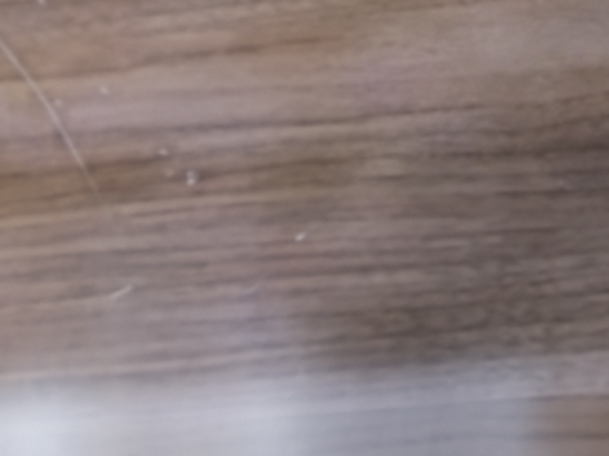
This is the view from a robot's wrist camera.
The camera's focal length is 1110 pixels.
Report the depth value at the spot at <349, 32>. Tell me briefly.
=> 12in, roughly.
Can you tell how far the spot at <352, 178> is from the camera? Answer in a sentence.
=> The camera is 12in from the spot at <352, 178>.
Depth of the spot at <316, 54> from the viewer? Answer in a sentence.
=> I'd estimate 12in.
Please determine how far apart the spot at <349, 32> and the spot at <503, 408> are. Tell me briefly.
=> Somewhere around 4in.
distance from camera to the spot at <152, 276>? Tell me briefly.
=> Roughly 12in.
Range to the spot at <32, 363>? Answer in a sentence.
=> The spot at <32, 363> sits about 12in away.
